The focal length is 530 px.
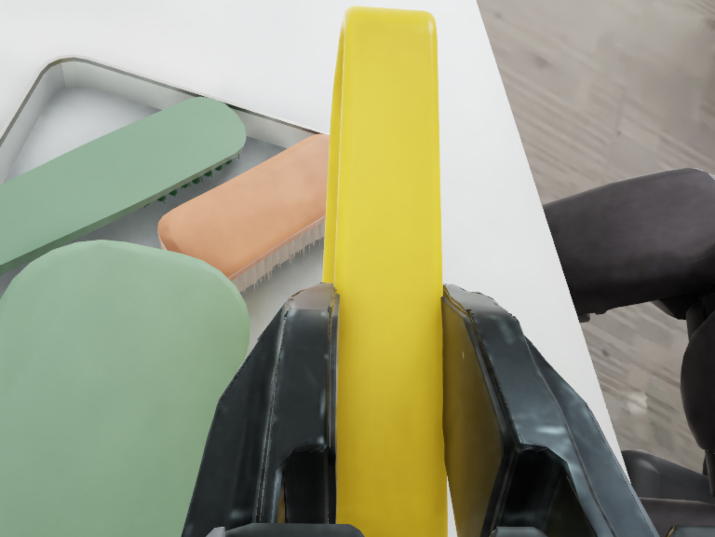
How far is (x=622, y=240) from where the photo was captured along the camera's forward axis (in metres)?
0.38

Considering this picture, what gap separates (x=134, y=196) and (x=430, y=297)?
0.494 ft

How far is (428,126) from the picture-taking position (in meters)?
0.11

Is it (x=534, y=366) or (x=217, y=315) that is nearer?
(x=534, y=366)

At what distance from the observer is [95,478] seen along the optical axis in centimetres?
14.2

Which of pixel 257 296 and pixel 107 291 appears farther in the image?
pixel 257 296

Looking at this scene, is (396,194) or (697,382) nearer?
(396,194)

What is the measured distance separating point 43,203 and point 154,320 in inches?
2.90

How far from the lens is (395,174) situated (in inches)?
4.10

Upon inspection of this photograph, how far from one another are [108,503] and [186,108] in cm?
15.7

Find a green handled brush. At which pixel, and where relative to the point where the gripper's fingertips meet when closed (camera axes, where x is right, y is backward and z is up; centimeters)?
[186, 150], offset (-7.5, -11.0, 5.3)

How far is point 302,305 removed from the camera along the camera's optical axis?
0.269ft

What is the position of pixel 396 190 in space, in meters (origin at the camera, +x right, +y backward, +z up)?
(0.007, -0.103, 0.015)

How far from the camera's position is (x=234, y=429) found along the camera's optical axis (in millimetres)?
66

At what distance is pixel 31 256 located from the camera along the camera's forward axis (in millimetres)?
190

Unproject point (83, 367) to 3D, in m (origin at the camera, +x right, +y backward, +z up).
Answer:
(-0.078, -0.152, -0.028)

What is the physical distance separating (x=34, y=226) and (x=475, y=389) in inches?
7.08

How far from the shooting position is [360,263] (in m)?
0.10
